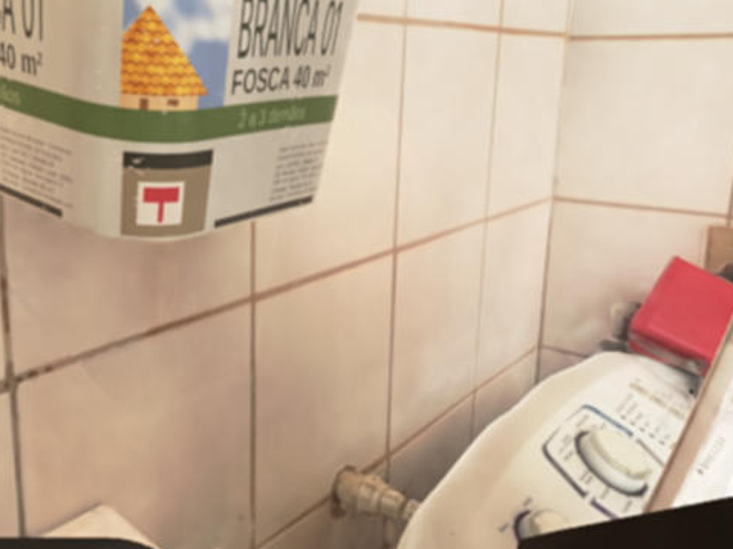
Straight-line distance, the white washing machine programme knob seen at (631, 470) to the spot at pixel (560, 482): 7 cm.
distance from the spot at pixel (91, 49) to the spot at pixel (270, 84) is roughly 7 cm
In this photo, of the spot at pixel (91, 49) and the white washing machine programme knob seen at (631, 470), the more distant one is the white washing machine programme knob seen at (631, 470).
From the camera's viewpoint, the farther of the spot at pixel (270, 84) and the spot at pixel (571, 398) is the spot at pixel (571, 398).
The distance between the lens and the spot at pixel (658, 534) is 9 cm.
